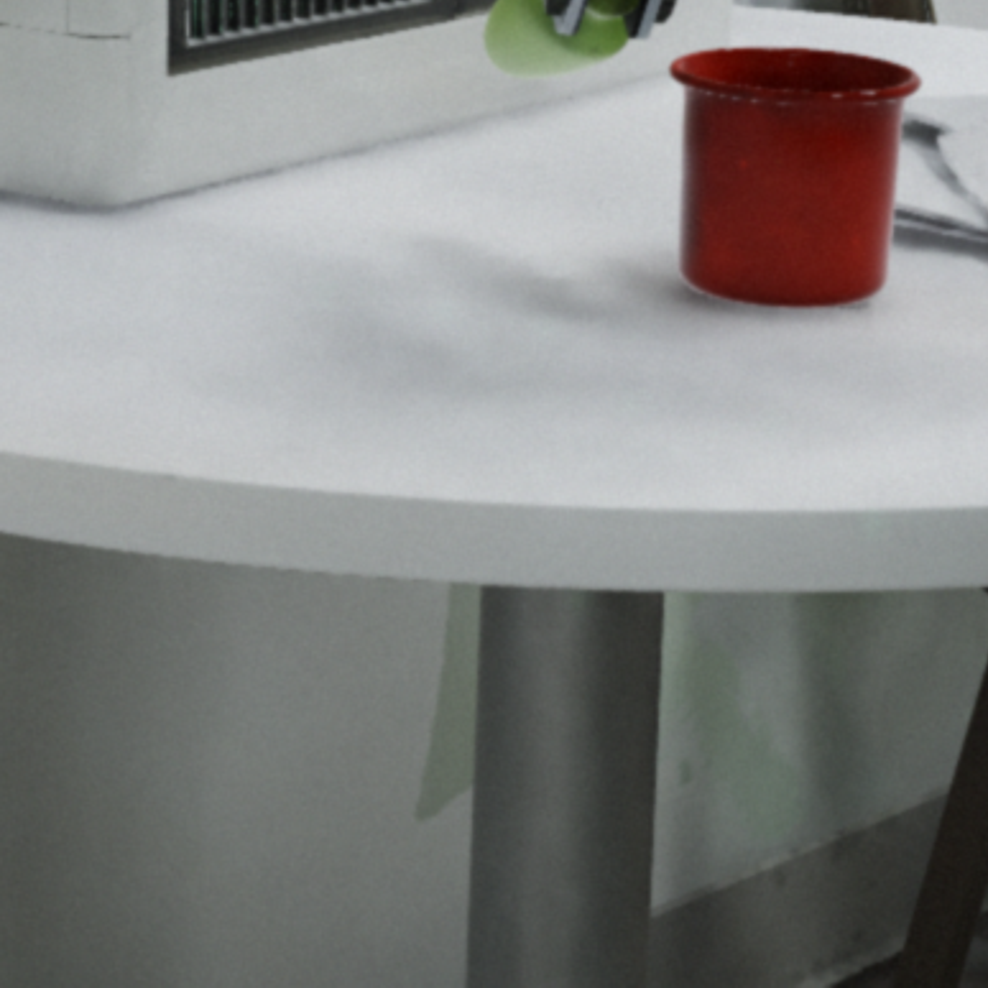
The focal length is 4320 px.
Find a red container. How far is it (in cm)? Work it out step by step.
Position in the image: (813, 238)
Opposite edges: (682, 177), (898, 177)
Span in the image = 898 - 682 = 216 px
Real span ≈ 7.9 cm
Depth = focal length × real span / span in the image = 4320 × 7.9 / 216 = 158.0 cm
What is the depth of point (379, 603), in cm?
244.5
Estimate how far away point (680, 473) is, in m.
1.356
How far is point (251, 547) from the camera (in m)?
1.326
